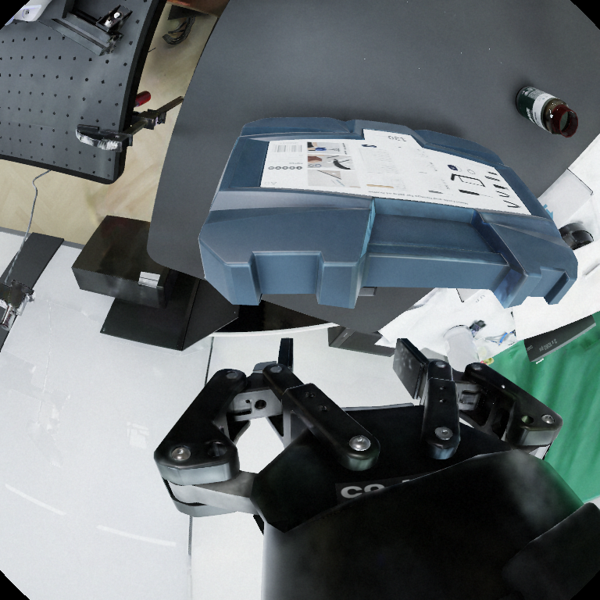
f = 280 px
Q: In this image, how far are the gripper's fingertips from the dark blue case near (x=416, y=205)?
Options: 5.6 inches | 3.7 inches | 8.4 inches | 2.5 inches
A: 5.6 inches
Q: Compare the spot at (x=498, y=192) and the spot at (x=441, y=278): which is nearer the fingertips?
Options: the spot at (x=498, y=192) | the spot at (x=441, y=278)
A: the spot at (x=441, y=278)
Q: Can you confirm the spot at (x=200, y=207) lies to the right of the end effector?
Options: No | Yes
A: No
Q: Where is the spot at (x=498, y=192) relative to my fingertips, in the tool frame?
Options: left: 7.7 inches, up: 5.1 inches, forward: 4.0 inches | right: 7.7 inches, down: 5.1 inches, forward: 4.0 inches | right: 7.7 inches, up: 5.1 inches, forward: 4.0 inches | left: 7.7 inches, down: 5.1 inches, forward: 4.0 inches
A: right: 7.7 inches, up: 5.1 inches, forward: 4.0 inches
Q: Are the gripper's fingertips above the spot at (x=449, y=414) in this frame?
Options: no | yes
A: yes
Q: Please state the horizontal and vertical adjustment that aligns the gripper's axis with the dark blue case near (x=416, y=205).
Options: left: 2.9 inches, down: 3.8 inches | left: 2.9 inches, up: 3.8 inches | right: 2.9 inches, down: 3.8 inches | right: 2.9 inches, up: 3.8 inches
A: right: 2.9 inches, up: 3.8 inches
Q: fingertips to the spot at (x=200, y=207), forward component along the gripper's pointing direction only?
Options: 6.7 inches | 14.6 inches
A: 14.6 inches
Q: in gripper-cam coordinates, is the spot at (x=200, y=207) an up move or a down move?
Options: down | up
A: up
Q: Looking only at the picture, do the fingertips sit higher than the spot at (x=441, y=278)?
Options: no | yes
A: no
